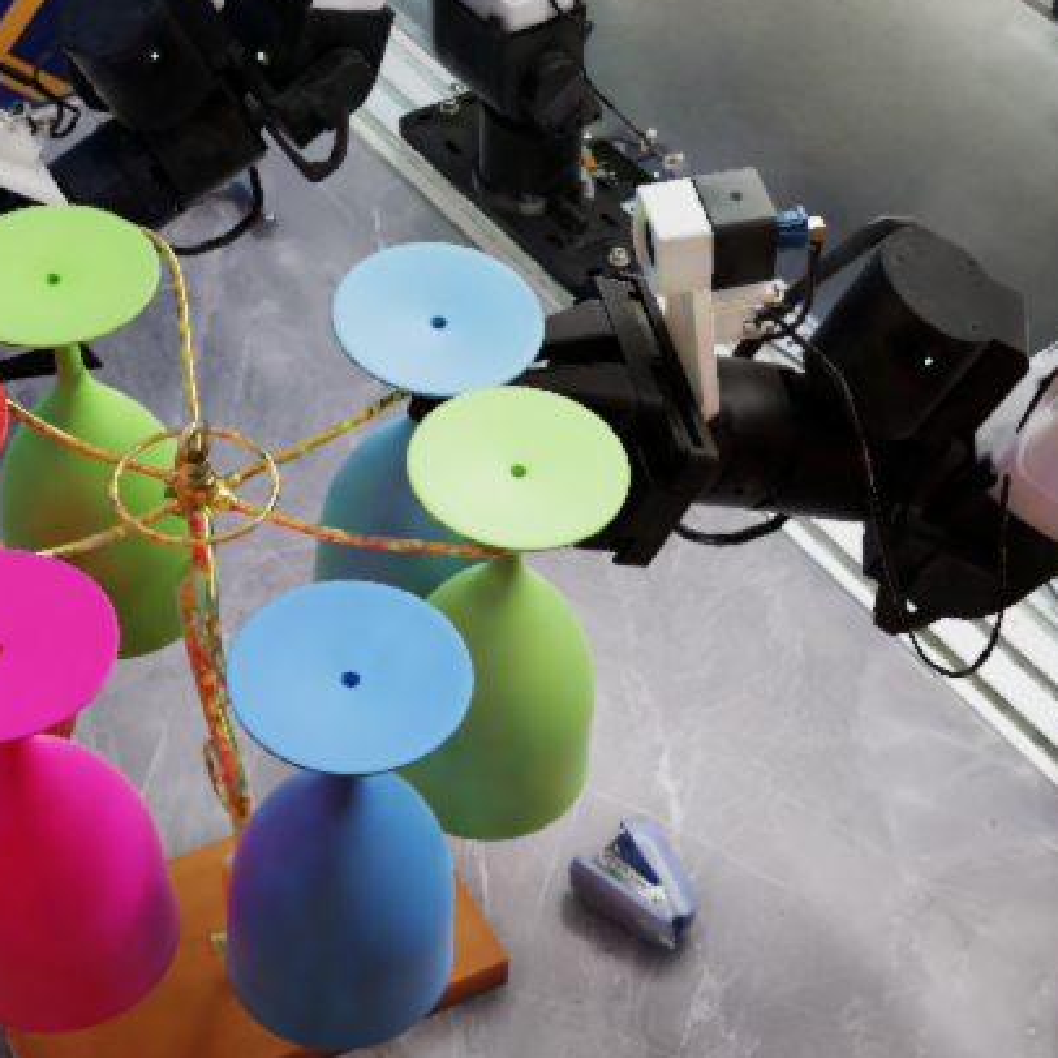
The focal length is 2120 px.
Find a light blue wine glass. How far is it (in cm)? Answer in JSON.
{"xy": [394, 300], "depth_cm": 75.1}
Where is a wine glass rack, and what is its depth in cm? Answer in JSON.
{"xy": [181, 1020], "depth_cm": 92.7}
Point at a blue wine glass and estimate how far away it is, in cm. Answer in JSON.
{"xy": [360, 900], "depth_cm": 69.8}
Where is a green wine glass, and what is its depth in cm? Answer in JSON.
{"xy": [14, 295], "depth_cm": 74.0}
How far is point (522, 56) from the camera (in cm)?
120.1
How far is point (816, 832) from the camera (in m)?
1.050
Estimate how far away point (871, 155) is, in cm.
140.7
